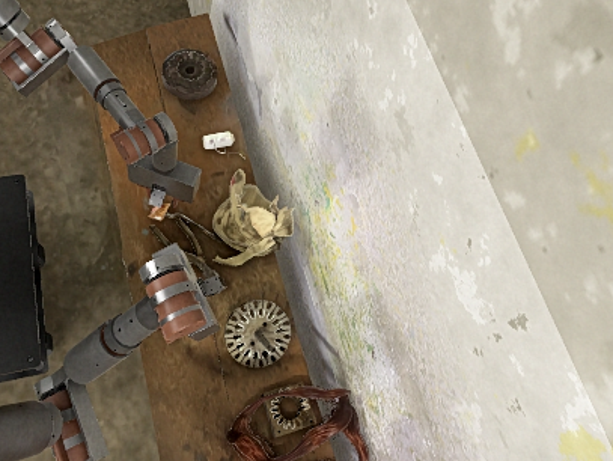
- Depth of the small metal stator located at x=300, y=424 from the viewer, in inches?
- ~43.1 inches.
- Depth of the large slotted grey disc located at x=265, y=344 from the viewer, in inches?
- ~40.9 inches.
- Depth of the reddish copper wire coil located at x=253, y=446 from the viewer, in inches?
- ~41.2 inches.
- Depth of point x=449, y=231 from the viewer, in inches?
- ~30.2 inches.
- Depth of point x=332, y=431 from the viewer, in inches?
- ~42.9 inches.
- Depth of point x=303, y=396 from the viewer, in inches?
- ~43.5 inches.
